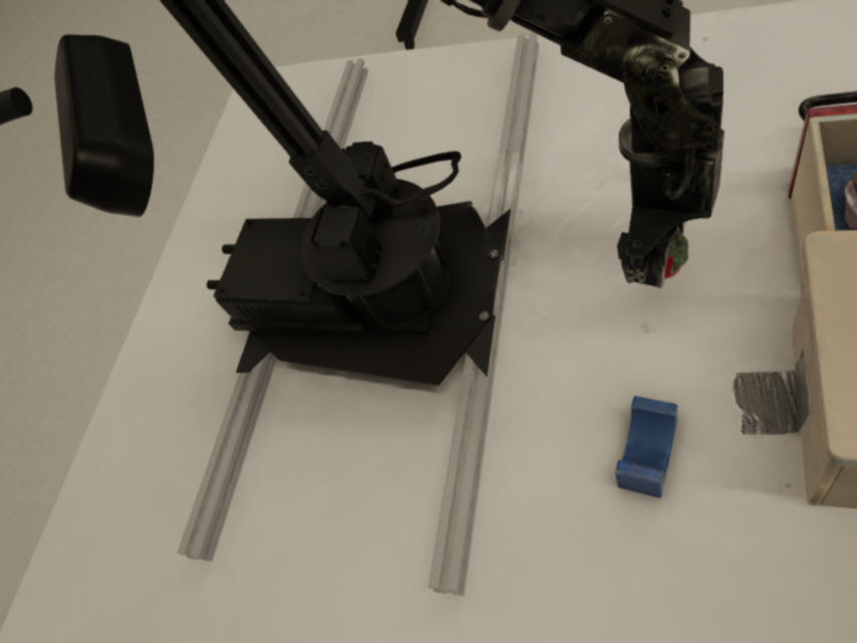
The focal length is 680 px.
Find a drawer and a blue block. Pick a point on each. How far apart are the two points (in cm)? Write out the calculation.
Drawer: at (837, 130), depth ≈ 48.3 cm
Blue block: at (649, 480), depth ≈ 44.1 cm
Offset across the image ≈ 28.3 cm
Depth offset = 48.3 − 44.1 = 4.2 cm
Total distance = √(offset across the image² + depth offset²) = √(28.3² + 4.2²) = 28.6 cm
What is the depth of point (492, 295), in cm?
56.1
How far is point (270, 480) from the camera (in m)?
0.559
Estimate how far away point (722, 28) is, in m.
0.683
